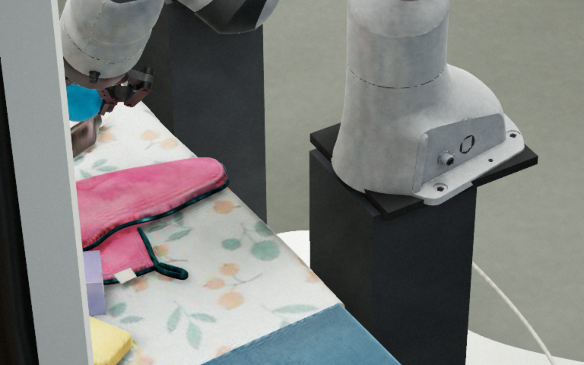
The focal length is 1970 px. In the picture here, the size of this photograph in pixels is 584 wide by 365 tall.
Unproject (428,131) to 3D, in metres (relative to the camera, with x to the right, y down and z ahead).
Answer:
(0.150, -0.055, 2.156)

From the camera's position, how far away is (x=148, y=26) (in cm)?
187.1

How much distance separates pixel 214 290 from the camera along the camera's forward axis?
2.087m

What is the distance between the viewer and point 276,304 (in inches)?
81.42

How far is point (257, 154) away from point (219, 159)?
6.2 centimetres

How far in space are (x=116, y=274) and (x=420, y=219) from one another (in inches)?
14.26

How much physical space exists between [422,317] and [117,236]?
404 mm

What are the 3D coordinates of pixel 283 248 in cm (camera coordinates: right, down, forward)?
(-1.0, 7.2, 214.0)

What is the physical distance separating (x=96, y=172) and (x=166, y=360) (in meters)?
0.327

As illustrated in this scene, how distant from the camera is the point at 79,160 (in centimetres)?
226.5

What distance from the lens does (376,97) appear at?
2.140 m

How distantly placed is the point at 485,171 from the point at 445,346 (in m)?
0.264

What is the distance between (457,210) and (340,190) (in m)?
0.137

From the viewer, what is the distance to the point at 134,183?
218.7cm

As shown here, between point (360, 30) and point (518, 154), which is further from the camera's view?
point (518, 154)

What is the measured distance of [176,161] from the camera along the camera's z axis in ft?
7.321

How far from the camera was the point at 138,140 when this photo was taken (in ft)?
7.529

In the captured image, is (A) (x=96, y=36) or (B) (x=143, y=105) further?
(B) (x=143, y=105)

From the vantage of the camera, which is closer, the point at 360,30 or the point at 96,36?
the point at 96,36

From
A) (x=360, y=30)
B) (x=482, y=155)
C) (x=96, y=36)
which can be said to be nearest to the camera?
(x=96, y=36)

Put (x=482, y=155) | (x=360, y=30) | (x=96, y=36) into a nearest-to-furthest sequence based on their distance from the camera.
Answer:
(x=96, y=36)
(x=360, y=30)
(x=482, y=155)

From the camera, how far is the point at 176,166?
2.220m

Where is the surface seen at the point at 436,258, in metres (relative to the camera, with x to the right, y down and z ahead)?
(0.168, 0.089, 2.281)
